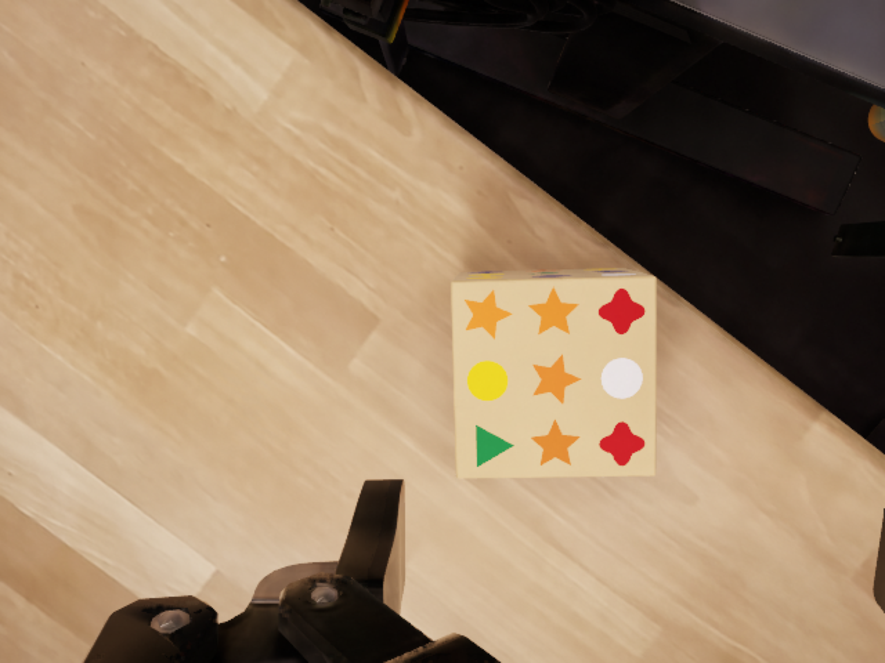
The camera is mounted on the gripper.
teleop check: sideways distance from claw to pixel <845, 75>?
right: 8.8 centimeters
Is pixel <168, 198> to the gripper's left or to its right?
left
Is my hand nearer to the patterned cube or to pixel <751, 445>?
the patterned cube
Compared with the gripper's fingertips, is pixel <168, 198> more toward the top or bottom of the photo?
top
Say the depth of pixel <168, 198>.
29.3 centimeters
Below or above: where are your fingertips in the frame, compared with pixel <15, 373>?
below
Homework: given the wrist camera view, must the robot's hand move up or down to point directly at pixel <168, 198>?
up
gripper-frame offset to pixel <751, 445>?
right: 6.5 centimeters, down: 3.6 centimeters, forward: 12.3 centimeters
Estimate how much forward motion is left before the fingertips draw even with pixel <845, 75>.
13.4 centimeters
